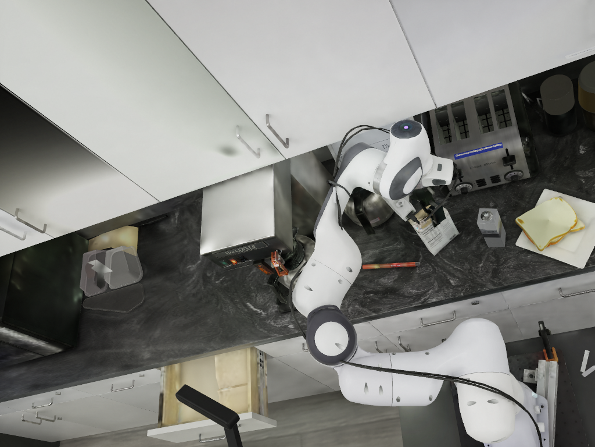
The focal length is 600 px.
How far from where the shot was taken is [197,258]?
7.024 feet

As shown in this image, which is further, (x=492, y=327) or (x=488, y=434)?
(x=492, y=327)

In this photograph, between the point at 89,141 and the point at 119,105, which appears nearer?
the point at 119,105

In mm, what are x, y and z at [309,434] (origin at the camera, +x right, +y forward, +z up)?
(52, 2583, -911)

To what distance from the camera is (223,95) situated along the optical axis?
132.4cm

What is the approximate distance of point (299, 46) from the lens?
3.979 feet

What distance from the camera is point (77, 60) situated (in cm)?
121.0

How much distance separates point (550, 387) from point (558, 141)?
695 millimetres

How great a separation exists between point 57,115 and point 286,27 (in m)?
0.57

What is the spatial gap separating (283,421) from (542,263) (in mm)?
1504

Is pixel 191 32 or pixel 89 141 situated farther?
pixel 89 141

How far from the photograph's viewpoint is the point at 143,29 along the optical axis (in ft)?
3.78

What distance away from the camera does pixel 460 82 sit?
4.370 ft

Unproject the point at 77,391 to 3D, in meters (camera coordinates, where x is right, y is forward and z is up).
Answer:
(-0.843, 2.290, -0.643)

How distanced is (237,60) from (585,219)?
1.01m

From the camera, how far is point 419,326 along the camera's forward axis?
188.0cm

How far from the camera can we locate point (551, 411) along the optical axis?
148.6 cm
